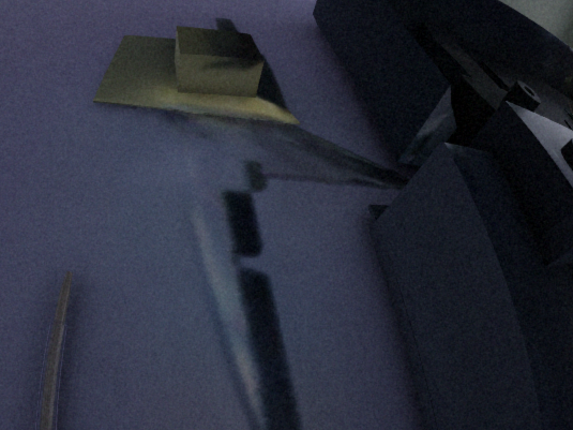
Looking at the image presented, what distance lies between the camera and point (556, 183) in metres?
0.068

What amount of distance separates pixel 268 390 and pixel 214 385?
0.047 ft

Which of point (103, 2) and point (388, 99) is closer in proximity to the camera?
point (388, 99)

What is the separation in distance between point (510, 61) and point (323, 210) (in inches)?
12.77

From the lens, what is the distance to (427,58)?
0.122 meters

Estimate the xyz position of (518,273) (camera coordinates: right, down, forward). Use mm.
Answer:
(56, 14, 66)

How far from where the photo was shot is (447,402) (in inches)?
2.98

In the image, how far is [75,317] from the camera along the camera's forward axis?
0.256 ft

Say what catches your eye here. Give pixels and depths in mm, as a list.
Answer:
- small rectangular block (238,61): 139 mm
- yellowish-beige sheet (135,76): 149 mm

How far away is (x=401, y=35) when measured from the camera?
13.9 cm

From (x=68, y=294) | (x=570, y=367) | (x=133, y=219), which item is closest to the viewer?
(x=570, y=367)

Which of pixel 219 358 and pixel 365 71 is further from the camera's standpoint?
pixel 365 71

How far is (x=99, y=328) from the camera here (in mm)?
79

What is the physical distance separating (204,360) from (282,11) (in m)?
0.295

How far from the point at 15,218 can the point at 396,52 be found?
177 millimetres

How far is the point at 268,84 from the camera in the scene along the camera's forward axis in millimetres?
175

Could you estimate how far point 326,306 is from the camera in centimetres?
10.3

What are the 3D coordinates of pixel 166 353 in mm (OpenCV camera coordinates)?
(-32, 37, 81)
